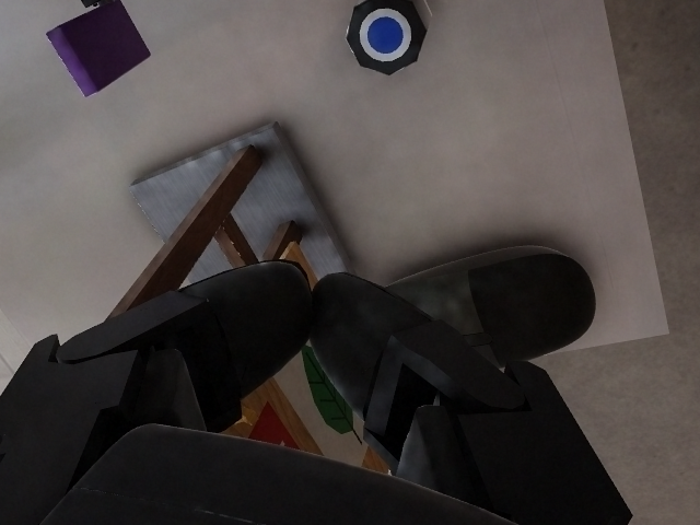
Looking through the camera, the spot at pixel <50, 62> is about three hundred fifty-two millimetres away.
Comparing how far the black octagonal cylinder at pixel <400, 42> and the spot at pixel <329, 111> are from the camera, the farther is the spot at pixel <329, 111>.
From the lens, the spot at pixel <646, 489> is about one thousand four hundred forty-seven millimetres away.
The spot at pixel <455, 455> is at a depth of one hundred six millimetres.
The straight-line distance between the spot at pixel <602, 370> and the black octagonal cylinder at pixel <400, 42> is one thousand one hundred sixty-nine millimetres.
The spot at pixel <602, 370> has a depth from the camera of one thousand three hundred four millimetres.
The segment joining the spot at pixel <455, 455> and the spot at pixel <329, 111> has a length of two hundred fifty-nine millimetres.
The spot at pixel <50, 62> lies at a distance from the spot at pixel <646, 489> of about one thousand four hundred sixty millimetres.
